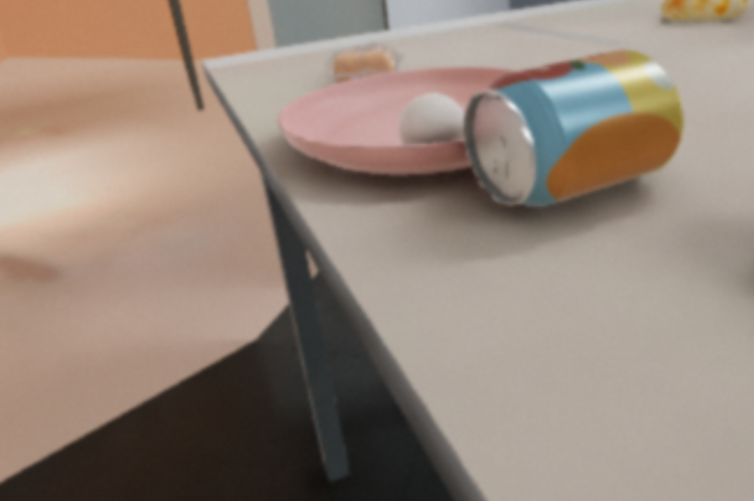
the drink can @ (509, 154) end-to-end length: 10.3cm.
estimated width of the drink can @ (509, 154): 6.1cm.
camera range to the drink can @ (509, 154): 26.8cm.
